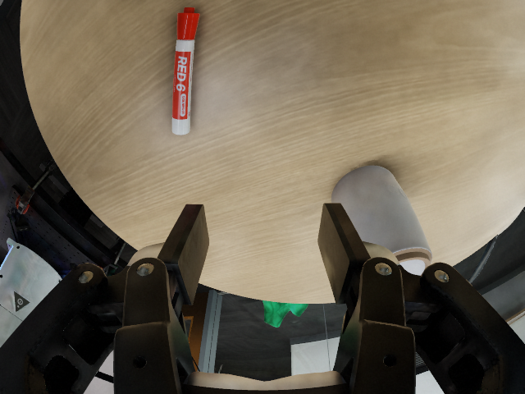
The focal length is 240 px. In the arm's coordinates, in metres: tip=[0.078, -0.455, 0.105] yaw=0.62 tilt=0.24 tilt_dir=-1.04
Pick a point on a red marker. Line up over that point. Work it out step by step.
Red marker: pixel (184, 110)
Spot straight below the gripper: (266, 108)
Error right in the image ≈ -0.075 m
Error up in the image ≈ 0.007 m
Image right, in the arm's axes = (cos(yaw), sin(yaw)) = (cos(0.62), sin(0.62)) = (0.814, 0.581)
Image up, in the arm's axes = (-sin(yaw), cos(yaw)) = (-0.581, 0.814)
Move = error right × image right + error up × image up = -0.075 × (0.814, 0.581) + 0.007 × (-0.581, 0.814) = (-0.065, -0.038) m
Goal = tip + move = (0.078, -0.455) + (-0.065, -0.038) = (0.013, -0.493) m
Length of the move = √((-0.065)² + (-0.038)²) = 0.075 m
Lined up before the move (within 0.02 m)? 0.075 ≥ 0.02, so no
